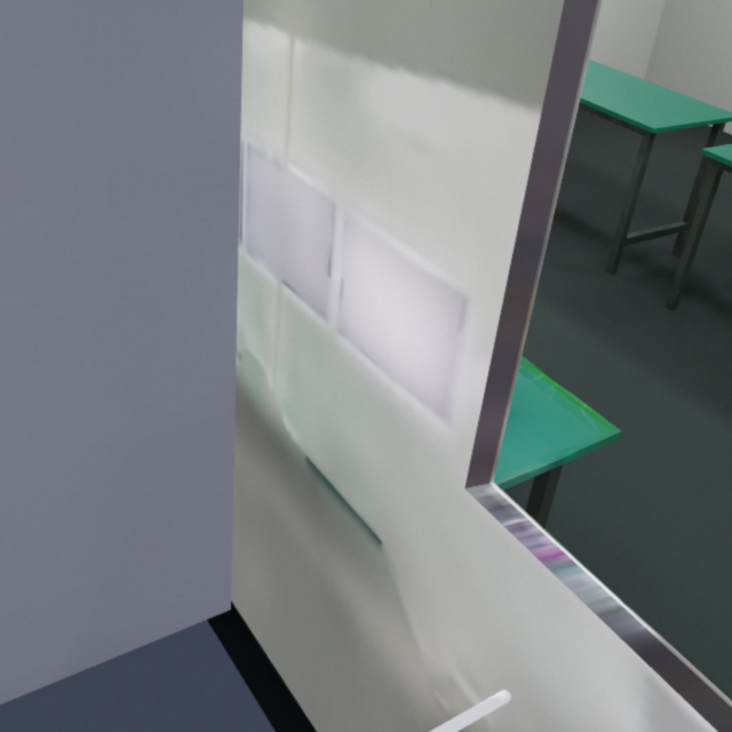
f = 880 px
Q: How far off is point x=617, y=466 from point x=717, y=630? Answer in m. Format: JSON
A: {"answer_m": 0.71}
Q: Need depth of point x=628, y=567 from the camera. Answer in m. Format: JSON
A: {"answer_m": 2.62}
Q: What's the z-distance of point x=598, y=565 from the camera? Answer in m. Format: JSON
A: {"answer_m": 2.62}
Q: What's the depth of point x=717, y=630 in this frame? Answer in m. Format: JSON
A: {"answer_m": 2.45}
Q: Estimate the distance from the camera to point x=715, y=578. Answer in m. Format: JSON
A: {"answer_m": 2.62}
Q: Depth of point x=617, y=466 from the viewer? Answer in m. Format: JSON
A: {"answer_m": 3.03}
Q: Depth of point x=566, y=375 from the viewer? Answer in m. Format: JSON
A: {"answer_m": 3.49}
Q: Quick one: depth of point x=626, y=406? Answer in m. Format: JSON
A: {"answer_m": 3.35}
